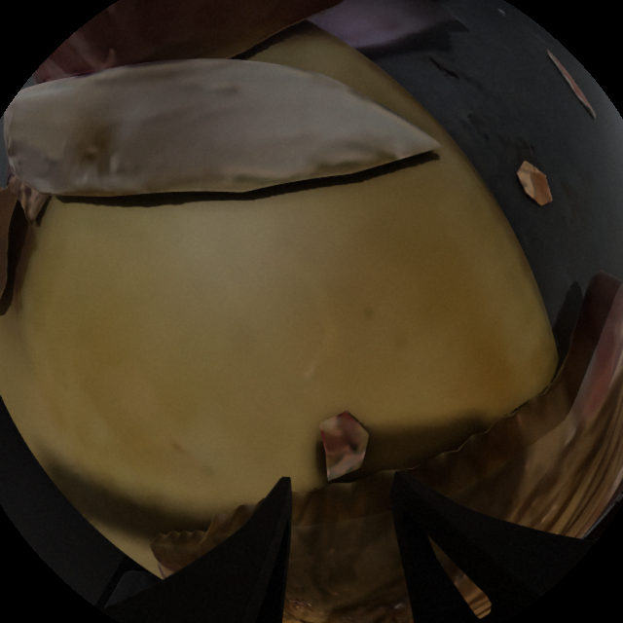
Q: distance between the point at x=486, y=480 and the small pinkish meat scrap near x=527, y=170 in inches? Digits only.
7.3
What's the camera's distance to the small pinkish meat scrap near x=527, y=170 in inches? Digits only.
4.2
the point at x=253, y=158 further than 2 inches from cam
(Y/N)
Y
